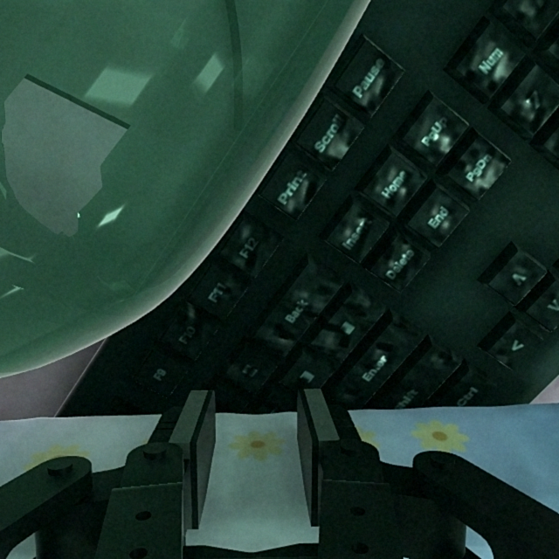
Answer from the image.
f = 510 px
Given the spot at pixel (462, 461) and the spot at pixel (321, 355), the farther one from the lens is the spot at pixel (321, 355).
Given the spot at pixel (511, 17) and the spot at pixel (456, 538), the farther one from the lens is the spot at pixel (511, 17).
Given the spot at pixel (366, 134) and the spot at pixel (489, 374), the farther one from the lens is the spot at pixel (489, 374).
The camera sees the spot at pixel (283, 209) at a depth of 16.3 centimetres.
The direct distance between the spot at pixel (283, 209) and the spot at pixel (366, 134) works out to 3.5 centimetres.
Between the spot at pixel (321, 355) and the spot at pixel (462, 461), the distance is 8.6 centimetres.
